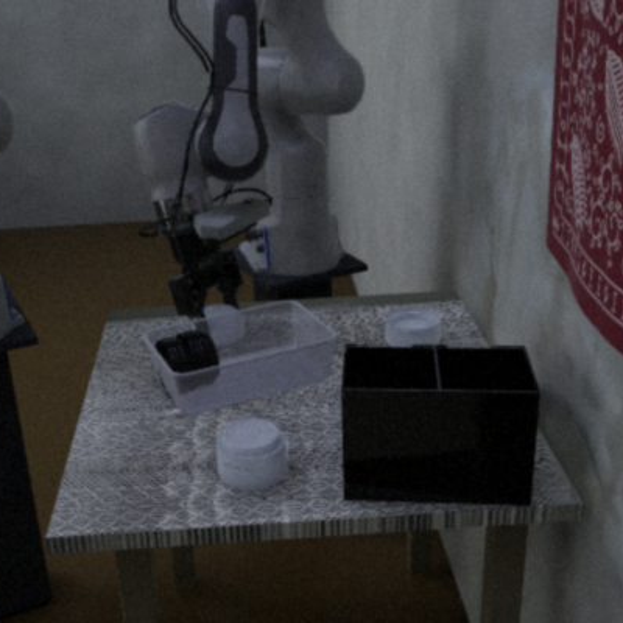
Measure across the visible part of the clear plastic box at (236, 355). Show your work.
Real size ≈ 25.6 cm
Opposite edges: (157, 375), (333, 331)
Size in pixels = √((333 − 157)² + (375 − 331)²) = 181 px
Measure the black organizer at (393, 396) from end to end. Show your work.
Real size ≈ 20.5 cm
Opposite edges: (342, 422), (536, 426)
Size in pixels = √((536 − 342)² + (426 − 422)²) = 194 px
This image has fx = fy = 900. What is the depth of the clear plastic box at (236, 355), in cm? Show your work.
Distance = focal length × real size / size in pixels = 900 × 25.6 / 181 = 127.3 cm
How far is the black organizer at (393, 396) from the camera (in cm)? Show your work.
Distance = focal length × real size / size in pixels = 900 × 20.5 / 194 = 95.1 cm
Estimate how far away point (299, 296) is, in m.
1.689
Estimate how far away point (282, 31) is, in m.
1.458
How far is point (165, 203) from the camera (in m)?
1.328
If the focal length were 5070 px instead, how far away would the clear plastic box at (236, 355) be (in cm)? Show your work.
Distance = focal length × real size / size in pixels = 5070 × 25.6 / 181 = 717.1 cm
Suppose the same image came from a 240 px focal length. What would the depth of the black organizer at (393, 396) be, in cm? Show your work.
Distance = focal length × real size / size in pixels = 240 × 20.5 / 194 = 25.4 cm
